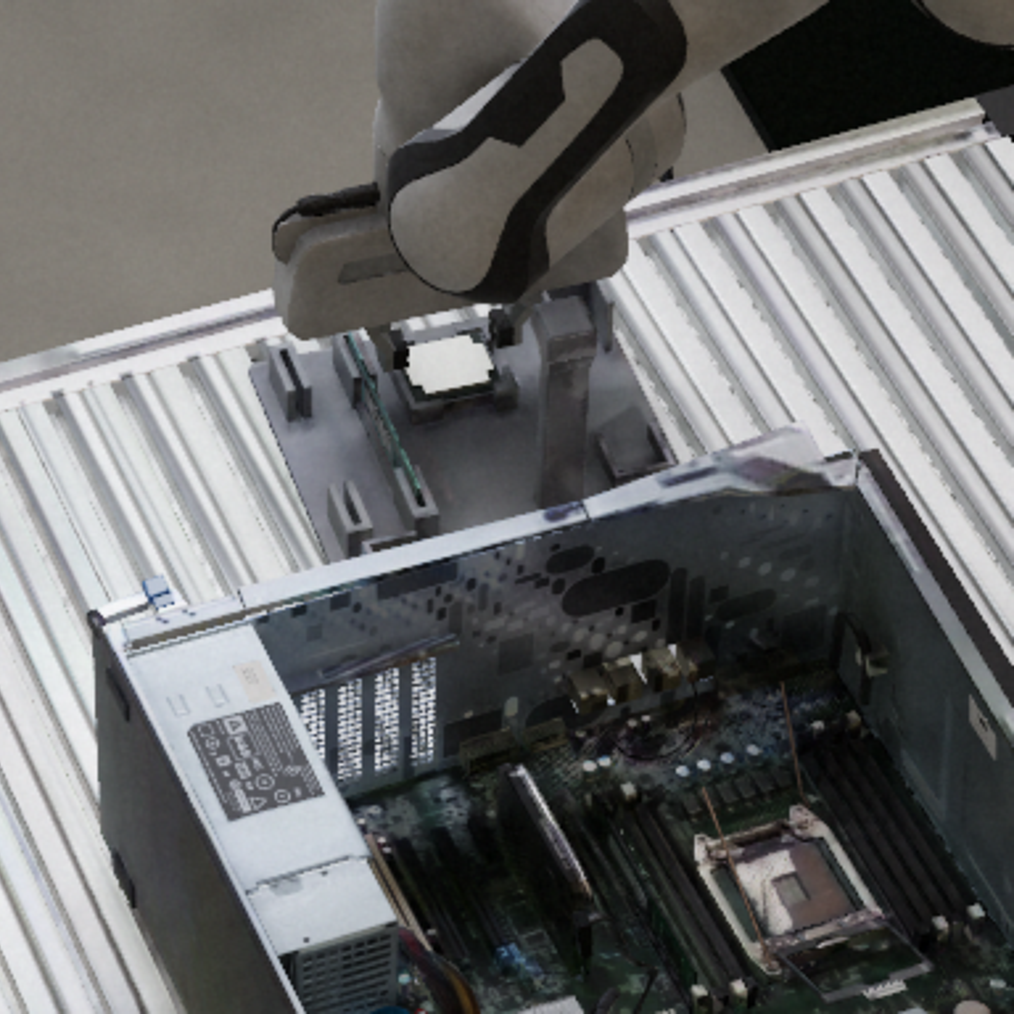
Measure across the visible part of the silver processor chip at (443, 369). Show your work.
Actual size ≈ 5.2 cm
Endpoints: (404, 377), (490, 360)
Size in pixels = √((490 - 404)² + (377 - 360)²) = 88 px
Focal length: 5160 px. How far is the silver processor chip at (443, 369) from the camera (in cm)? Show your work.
Depth = focal length · actual size / size in pixels = 5160 · 5.2 / 88 = 304.9 cm
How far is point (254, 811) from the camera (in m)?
2.502
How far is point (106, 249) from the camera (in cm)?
427.4
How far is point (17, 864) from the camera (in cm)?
270.9
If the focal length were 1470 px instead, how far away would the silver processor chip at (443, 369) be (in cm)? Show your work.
Depth = focal length · actual size / size in pixels = 1470 · 5.2 / 88 = 86.9 cm
